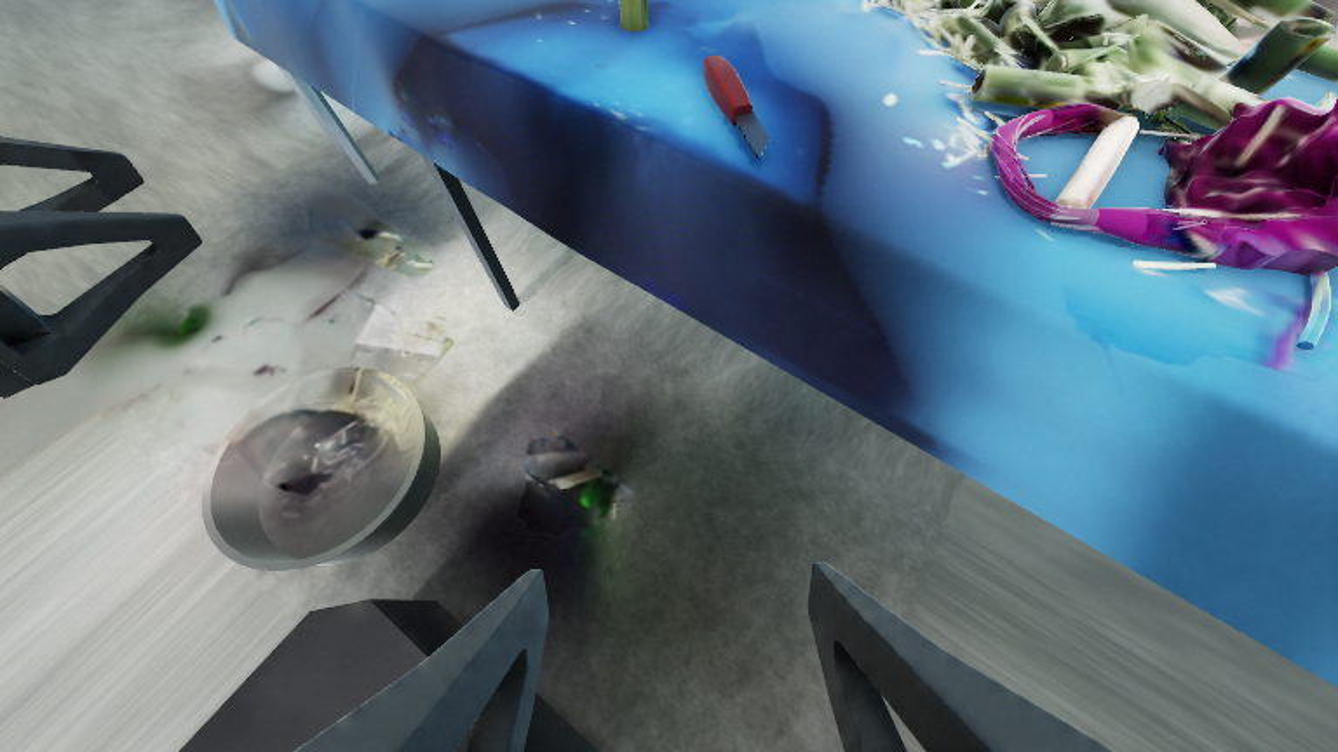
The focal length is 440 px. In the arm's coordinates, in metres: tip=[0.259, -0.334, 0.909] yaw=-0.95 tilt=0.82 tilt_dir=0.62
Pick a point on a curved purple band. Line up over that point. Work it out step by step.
Curved purple band: pixel (1176, 234)
Spot straight below the gripper: (671, 603)
Gap right in the image ≈ 0.311 m
Gap up in the image ≈ 0.191 m
Image right, in the arm's axes = (cos(yaw), sin(yaw)) = (cos(-0.95), sin(-0.95)) = (0.582, -0.813)
Image up, in the arm's axes = (-sin(yaw), cos(yaw)) = (0.813, 0.582)
Move = gap right × image right + gap up × image up = 0.311 × (0.582, -0.813) + 0.191 × (0.813, 0.582) = (0.336, -0.142) m
Target = tip + move = (0.259, -0.334) + (0.336, -0.142) = (0.595, -0.476) m
Length of the move = √(0.336² + (-0.142)²) = 0.365 m
Lined up before the move (within 0.02 m)? 0.365 ≥ 0.02, so no
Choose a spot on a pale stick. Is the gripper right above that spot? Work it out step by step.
Pale stick: pixel (1117, 134)
Spot straight below the gripper: (671, 603)
Gap right in the image ≈ 0.317 m
Gap up in the image ≈ 0.281 m
Image right, in the arm's axes = (cos(yaw), sin(yaw)) = (cos(-0.95), sin(-0.95)) = (0.582, -0.813)
Image up, in the arm's axes = (-sin(yaw), cos(yaw)) = (0.813, 0.582)
Move = gap right × image right + gap up × image up = 0.317 × (0.582, -0.813) + 0.281 × (0.813, 0.582) = (0.413, -0.094) m
Target = tip + move = (0.259, -0.334) + (0.413, -0.094) = (0.672, -0.428) m
Length of the move = √(0.413² + (-0.094)²) = 0.424 m
Lined up (within 0.02 m)? 0.424 ≥ 0.02, so no
